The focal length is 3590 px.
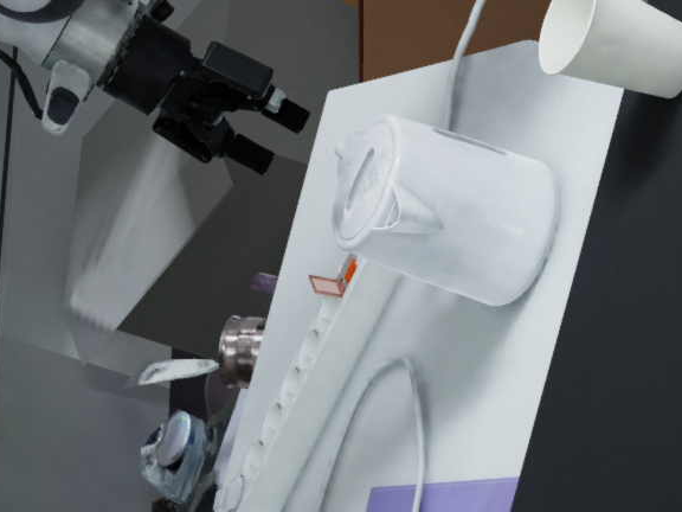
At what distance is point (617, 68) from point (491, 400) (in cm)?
35.5

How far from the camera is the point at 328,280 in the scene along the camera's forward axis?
11.066 feet

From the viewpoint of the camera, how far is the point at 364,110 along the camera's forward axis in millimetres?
3561

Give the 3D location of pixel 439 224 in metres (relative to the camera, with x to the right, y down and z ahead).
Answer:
(0.083, -0.026, 3.018)

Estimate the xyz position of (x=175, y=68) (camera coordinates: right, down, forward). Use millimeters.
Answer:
(-139, -158, 3015)

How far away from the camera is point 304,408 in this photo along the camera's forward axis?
338.6 cm

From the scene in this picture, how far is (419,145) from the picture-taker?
3.025m

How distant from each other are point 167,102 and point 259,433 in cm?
48.2

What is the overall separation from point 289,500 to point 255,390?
0.203 m

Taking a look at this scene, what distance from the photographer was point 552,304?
3.023 m

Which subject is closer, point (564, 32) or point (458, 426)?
point (564, 32)

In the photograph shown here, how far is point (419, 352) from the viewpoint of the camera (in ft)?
10.657

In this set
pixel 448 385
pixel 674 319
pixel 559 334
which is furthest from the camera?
pixel 448 385

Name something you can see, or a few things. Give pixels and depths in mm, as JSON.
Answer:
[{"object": "white electric kettle", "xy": [410, 176], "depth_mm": 3009}, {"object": "paper cup", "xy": [615, 29], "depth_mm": 2852}, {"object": "white extension cord", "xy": [328, 373], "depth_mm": 3374}, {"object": "kettle cable", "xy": [327, 481], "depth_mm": 3342}, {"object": "extension cord cable", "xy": [448, 127], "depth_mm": 3337}]

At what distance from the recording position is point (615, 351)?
2864mm

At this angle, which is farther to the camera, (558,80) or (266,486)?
(266,486)

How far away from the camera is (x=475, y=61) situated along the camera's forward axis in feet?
10.954

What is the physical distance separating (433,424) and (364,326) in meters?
0.215
